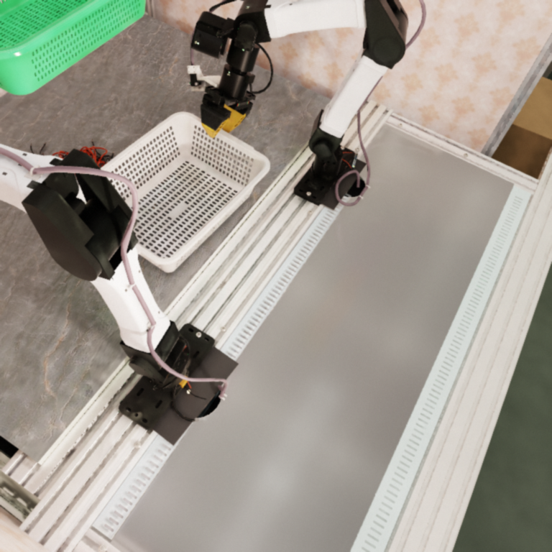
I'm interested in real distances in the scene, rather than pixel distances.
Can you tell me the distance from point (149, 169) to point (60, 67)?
1.105 ft

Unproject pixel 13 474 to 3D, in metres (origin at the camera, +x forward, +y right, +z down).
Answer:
(0.819, -0.427, 0.322)

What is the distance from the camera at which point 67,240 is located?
0.54 m

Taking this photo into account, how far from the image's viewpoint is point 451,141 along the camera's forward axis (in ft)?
4.35

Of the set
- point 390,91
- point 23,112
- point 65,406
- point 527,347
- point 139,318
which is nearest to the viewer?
point 139,318

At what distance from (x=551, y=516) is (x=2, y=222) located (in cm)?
177.1

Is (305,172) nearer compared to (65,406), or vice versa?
(65,406)

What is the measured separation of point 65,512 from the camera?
2.586 ft

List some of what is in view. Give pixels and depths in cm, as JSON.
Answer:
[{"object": "white plastic basket", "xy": [183, 134], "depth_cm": 115.5}]

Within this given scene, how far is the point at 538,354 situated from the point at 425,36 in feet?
4.23

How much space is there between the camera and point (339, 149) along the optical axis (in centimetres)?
116.7

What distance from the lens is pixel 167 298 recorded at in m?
0.99

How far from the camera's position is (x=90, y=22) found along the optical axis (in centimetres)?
80.0

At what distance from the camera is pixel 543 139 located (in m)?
1.38

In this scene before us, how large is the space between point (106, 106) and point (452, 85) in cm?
86.0

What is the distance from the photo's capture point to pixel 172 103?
1.29 metres

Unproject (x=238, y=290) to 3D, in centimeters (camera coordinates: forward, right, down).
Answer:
(102.2, -7.5, 3.0)

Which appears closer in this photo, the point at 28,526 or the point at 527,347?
the point at 28,526
